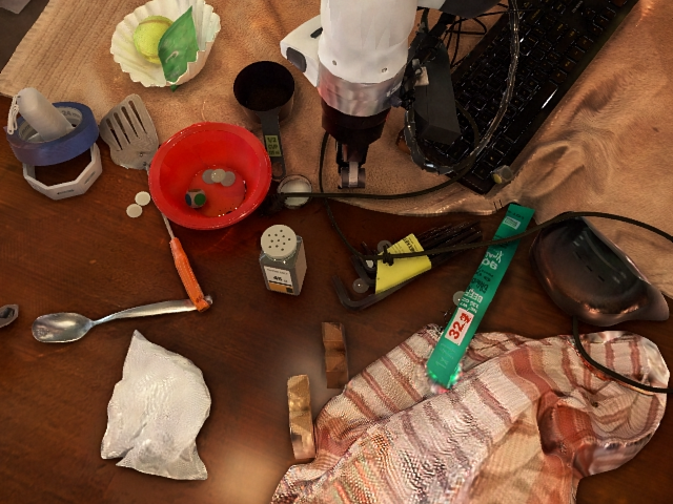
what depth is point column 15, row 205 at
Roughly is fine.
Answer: 0.89 m.
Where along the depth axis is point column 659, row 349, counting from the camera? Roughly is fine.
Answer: 0.80 m.
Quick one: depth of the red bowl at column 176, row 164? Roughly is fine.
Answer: 0.88 m.
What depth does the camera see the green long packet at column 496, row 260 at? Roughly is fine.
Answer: 0.82 m.
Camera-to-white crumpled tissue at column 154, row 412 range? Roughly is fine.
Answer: 0.76 m.
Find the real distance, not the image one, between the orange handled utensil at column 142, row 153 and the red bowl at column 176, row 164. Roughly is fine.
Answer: 0.06 m.
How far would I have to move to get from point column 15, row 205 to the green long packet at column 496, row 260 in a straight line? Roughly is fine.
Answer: 0.61 m.
